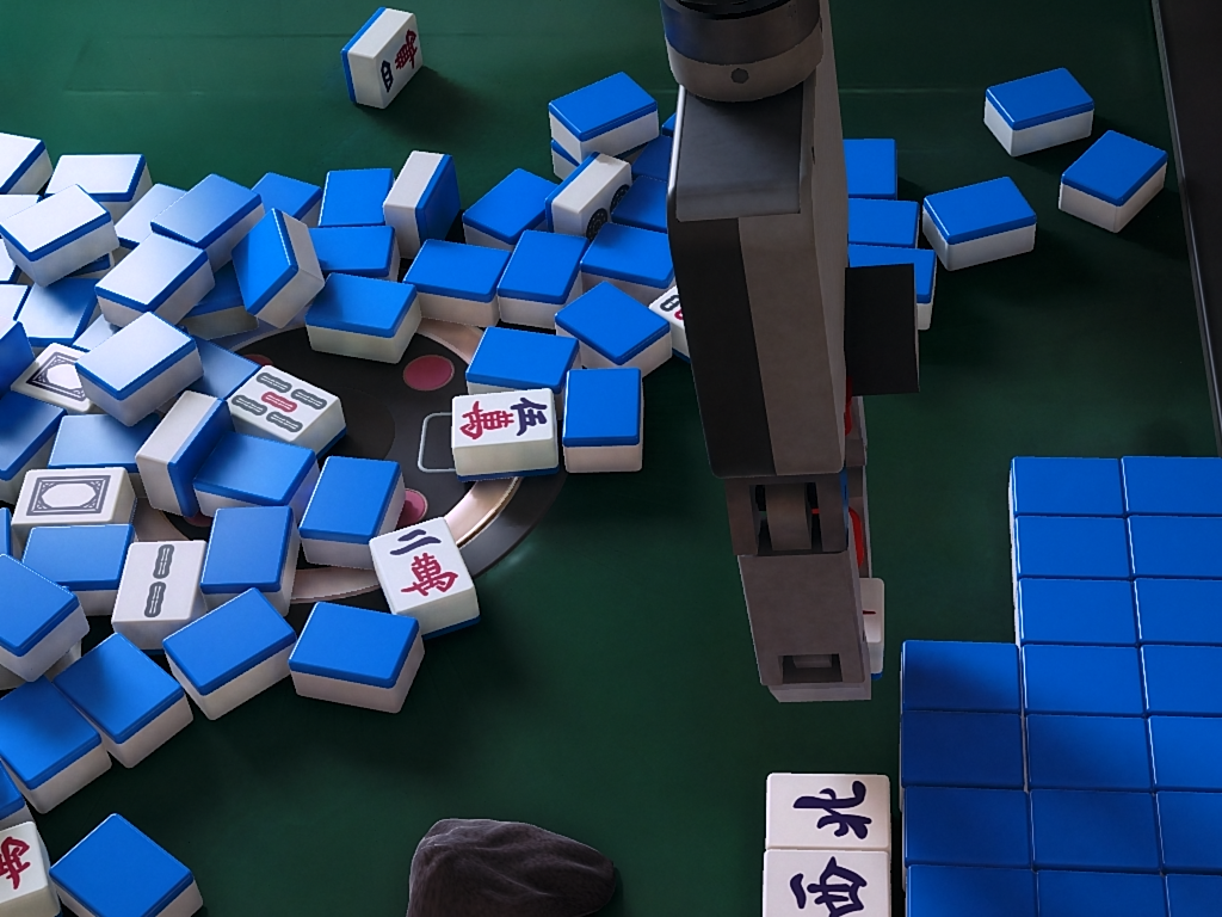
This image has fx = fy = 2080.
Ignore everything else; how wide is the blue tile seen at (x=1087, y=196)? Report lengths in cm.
roughly 4.4 centimetres
